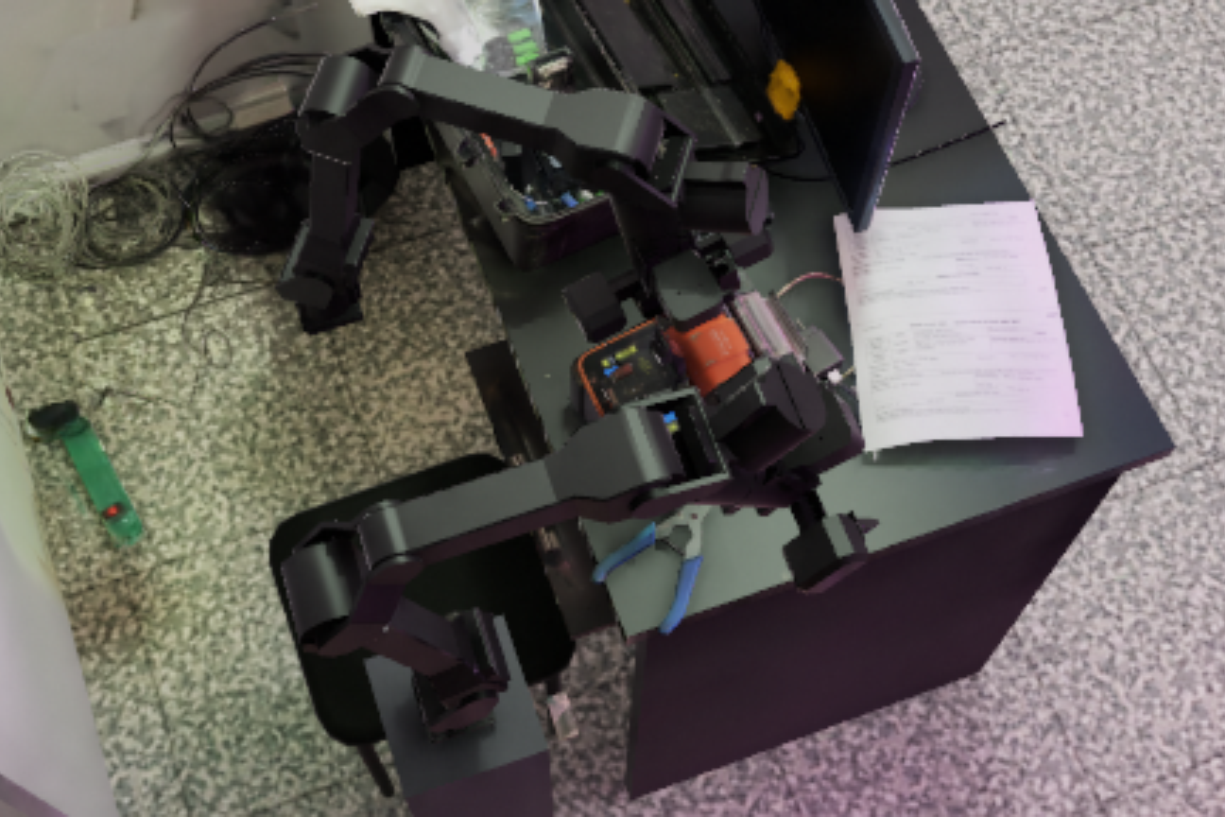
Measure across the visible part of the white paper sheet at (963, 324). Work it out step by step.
True size ≈ 21.5 cm
Edge pixels: (853, 339), (1059, 311)
Apparent size = √((1059 − 853)² + (339 − 311)²) = 208 px
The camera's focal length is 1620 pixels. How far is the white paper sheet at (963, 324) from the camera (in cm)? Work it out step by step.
Depth = focal length × true size ÷ apparent size = 1620 × 21.5 ÷ 208 = 167.5 cm
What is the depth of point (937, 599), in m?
1.908
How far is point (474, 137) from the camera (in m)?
1.646
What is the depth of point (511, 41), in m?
1.764
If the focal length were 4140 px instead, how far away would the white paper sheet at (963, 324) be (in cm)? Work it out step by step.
Depth = focal length × true size ÷ apparent size = 4140 × 21.5 ÷ 208 = 427.9 cm
